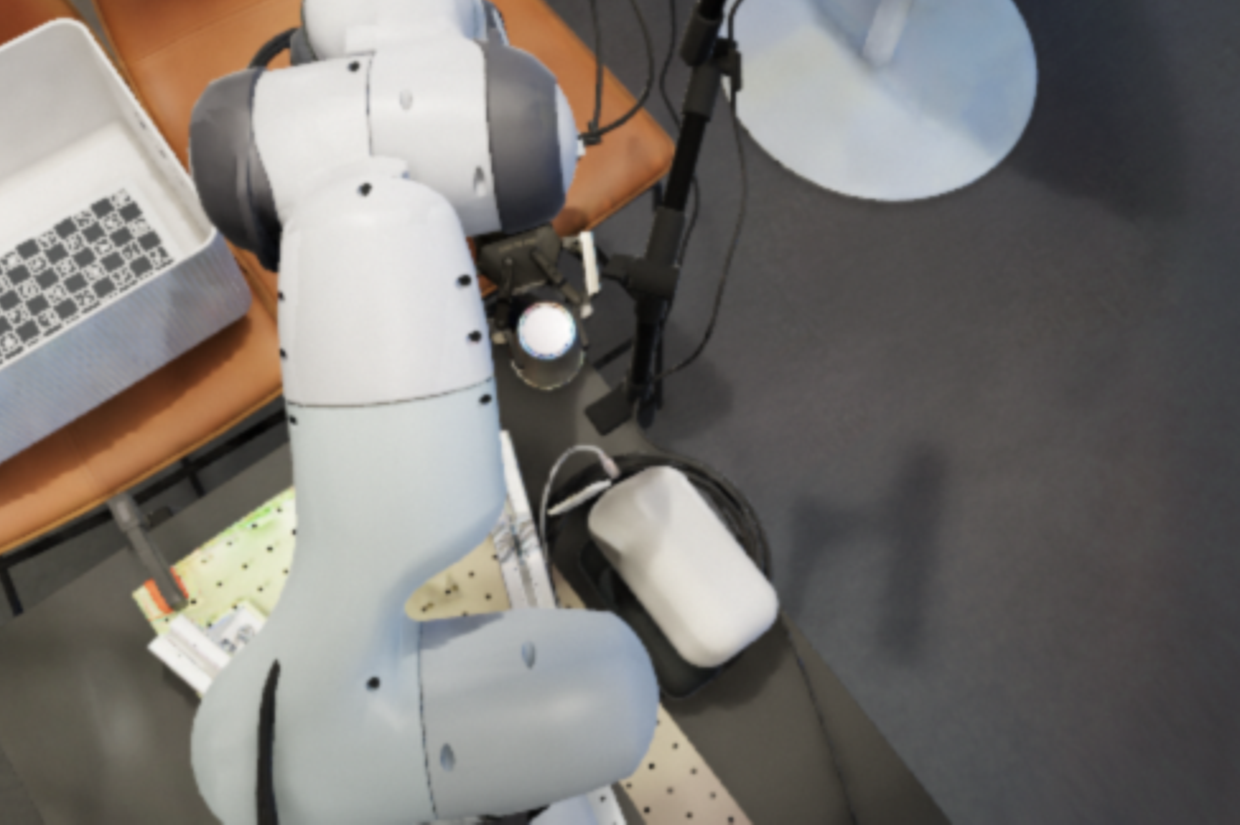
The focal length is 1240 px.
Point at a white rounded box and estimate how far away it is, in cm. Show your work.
Position in the image: (650, 576)
Opposite edges: (614, 486), (730, 659)
Apparent size = √((730 − 614)² + (659 − 486)²) = 208 px
Physical size ≈ 17.2 cm
Depth = focal length × physical size ÷ apparent size = 1240 × 17.2 ÷ 208 = 102.5 cm
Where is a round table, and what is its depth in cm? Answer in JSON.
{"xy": [866, 87], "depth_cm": 223.8}
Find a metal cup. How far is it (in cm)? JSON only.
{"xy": [538, 327], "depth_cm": 113.5}
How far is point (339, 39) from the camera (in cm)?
73.1
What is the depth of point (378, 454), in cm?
61.8
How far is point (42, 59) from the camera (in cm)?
117.4
